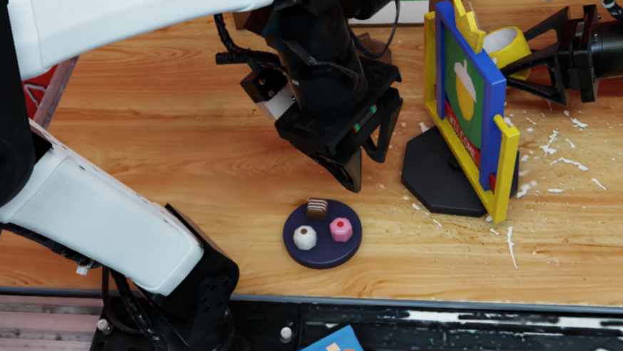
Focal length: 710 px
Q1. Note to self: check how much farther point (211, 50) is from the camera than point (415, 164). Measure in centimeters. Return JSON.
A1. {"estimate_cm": 18.5}

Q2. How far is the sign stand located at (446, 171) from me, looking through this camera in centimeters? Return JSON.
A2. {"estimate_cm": 77.7}

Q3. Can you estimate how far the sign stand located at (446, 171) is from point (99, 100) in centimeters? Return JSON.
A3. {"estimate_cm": 46.5}

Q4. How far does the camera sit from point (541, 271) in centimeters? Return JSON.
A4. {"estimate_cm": 70.4}

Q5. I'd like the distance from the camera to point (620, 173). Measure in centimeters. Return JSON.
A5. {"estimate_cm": 76.9}

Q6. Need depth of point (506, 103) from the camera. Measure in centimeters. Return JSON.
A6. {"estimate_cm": 85.1}

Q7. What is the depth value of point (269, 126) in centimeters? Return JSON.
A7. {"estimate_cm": 87.0}

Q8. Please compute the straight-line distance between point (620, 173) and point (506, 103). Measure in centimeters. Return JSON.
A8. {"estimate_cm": 15.5}

